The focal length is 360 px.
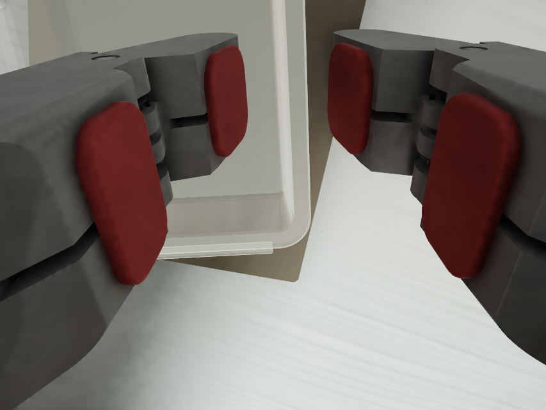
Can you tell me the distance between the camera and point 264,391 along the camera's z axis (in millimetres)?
275

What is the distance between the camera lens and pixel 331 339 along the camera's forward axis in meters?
0.252

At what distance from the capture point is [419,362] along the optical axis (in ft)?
0.819

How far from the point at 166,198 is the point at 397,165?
66mm

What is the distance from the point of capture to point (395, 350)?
0.815ft

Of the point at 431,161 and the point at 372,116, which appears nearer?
the point at 431,161

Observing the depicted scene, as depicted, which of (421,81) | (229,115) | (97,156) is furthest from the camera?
(229,115)

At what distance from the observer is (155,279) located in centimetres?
25.3

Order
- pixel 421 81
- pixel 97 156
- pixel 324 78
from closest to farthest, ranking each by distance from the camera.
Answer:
pixel 97 156, pixel 421 81, pixel 324 78

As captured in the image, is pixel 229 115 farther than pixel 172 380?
No

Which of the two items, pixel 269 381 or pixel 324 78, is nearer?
pixel 324 78

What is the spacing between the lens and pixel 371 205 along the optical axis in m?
0.216

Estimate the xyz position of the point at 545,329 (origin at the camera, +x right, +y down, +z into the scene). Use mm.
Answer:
(40, 18, 52)

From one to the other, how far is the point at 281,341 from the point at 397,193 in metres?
0.131

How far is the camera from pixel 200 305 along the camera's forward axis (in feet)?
0.839

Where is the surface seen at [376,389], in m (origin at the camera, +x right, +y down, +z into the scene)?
(0.075, 0.134, 0.262)

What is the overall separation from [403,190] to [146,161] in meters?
0.173

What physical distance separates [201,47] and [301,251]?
0.105m

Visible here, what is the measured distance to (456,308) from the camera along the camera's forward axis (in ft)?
0.761

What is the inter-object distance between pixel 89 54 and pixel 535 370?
1.007ft

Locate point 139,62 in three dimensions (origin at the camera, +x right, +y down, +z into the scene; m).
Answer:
(-0.029, -0.032, 0.082)

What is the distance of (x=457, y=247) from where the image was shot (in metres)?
0.063

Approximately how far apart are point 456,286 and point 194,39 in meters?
0.207
